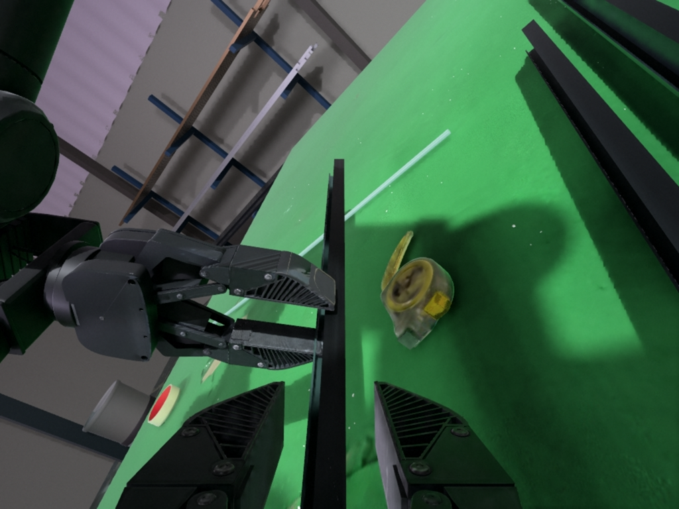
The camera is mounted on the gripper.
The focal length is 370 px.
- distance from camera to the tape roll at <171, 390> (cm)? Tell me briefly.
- The z-distance from the camera to the tape roll at <171, 390> is 75.2 centimeters.
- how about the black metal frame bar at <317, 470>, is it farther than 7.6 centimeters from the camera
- Yes.
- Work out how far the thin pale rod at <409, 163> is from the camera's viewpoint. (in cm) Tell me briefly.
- The thin pale rod at <409, 163> lies at roughly 51.4 centimeters from the camera.
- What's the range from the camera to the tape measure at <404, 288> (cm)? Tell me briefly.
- The range from the camera to the tape measure at <404, 288> is 31.4 centimeters.
